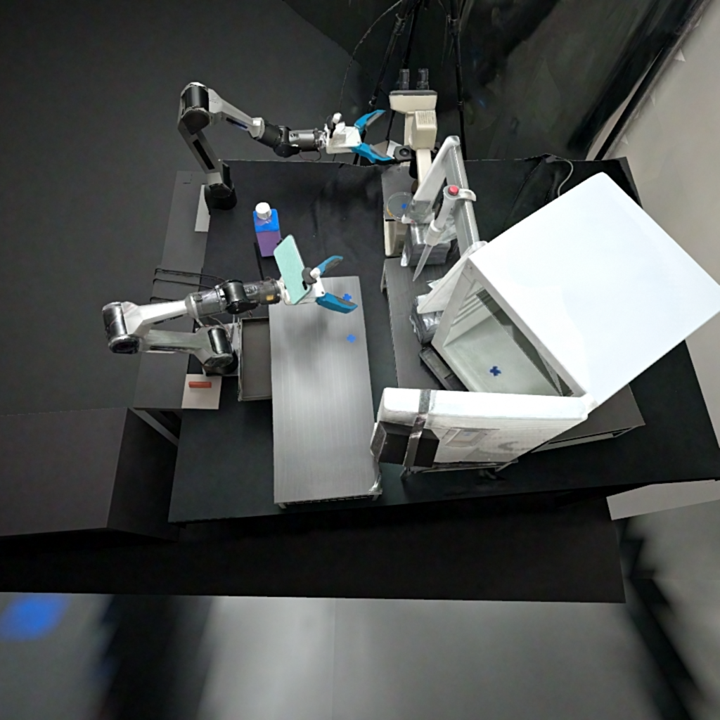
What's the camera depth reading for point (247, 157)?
In camera coordinates, point (247, 157) has a depth of 2.73 m.
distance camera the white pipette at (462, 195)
The camera sees the white pipette at (462, 195) at a depth of 1.14 m.
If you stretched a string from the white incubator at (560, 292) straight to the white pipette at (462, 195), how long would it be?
The distance from the white incubator at (560, 292) to the white pipette at (462, 195) is 0.31 m.
